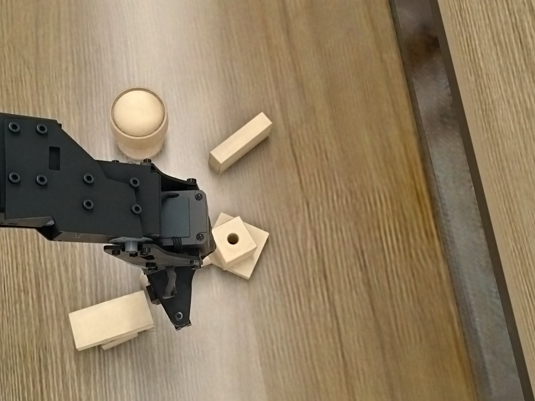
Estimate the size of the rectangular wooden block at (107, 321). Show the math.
True span ≈ 6.0 cm
Edge pixels: (72, 332), (149, 308)
Span in pixels = √((149 − 72)² + (332 − 308)²) = 81 px
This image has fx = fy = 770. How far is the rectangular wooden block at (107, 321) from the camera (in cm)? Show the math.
Distance = focal length × true span ÷ span in pixels = 770 × 6.0 ÷ 81 = 57.0 cm
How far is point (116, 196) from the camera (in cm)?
36.0
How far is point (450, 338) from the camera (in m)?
0.66
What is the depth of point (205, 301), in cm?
64.3
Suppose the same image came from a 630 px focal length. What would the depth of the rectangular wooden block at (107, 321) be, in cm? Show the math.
Distance = focal length × true span ÷ span in pixels = 630 × 6.0 ÷ 81 = 46.7 cm
